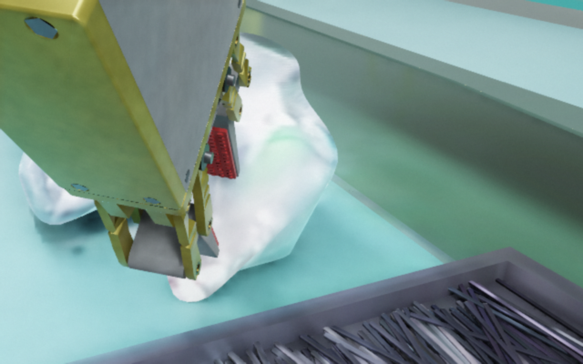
Q1. Find the distance between the surface at x=134, y=90 and the camera.
A1. 0.109 meters

Q2. What's the distance from my viewpoint to the dark grey strip near x=413, y=356?
A2. 0.279 meters

Q3. Next: the surface at x=66, y=129 or the surface at x=86, y=298, which is closer to the camera?
A3. The surface at x=66, y=129

Q4. How far does the surface at x=184, y=358 lie from the point of view of this shot?
A4. 0.262 meters

Q5. Out of the surface at x=506, y=300 and the surface at x=9, y=81, which is closer in?
A5. The surface at x=9, y=81

Q6. Any idea how far the dark grey strip near x=413, y=356 is from the surface at x=134, y=90?
A6. 0.226 meters

Q7. what is distance of the surface at x=482, y=306 to the camera
A7. 0.323 meters

